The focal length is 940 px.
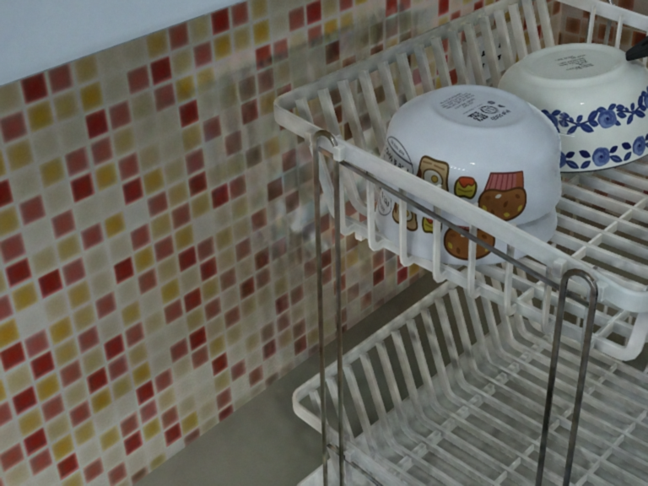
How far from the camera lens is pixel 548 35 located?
3.044 ft

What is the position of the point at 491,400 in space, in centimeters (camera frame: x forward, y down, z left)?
(98.7, 16.6, -17.7)

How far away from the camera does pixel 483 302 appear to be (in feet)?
3.414

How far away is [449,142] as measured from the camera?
25.72 inches

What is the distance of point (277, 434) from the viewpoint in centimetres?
104.0

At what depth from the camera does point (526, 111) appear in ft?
2.234

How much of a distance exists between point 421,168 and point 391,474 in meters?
0.283

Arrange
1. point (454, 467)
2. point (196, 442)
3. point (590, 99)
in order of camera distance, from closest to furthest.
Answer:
point (590, 99) → point (454, 467) → point (196, 442)

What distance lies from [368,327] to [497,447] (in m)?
0.302

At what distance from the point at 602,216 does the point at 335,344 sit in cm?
50.2

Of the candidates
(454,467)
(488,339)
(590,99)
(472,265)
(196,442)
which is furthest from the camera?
(488,339)

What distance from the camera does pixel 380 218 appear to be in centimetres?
72.2

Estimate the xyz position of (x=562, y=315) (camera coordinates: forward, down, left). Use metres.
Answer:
(0.574, 0.044, -0.146)

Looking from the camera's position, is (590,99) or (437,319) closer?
(590,99)

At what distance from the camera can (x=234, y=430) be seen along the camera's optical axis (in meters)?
1.048

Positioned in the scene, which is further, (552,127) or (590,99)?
(590,99)

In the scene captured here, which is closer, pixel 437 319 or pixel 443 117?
pixel 443 117

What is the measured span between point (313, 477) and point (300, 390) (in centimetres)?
12.0

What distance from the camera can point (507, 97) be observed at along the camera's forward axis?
70.4 cm

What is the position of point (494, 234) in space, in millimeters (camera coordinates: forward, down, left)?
(600, -5, -110)

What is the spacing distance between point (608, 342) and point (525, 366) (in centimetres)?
43.9

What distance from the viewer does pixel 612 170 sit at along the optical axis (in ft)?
2.628

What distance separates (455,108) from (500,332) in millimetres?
505
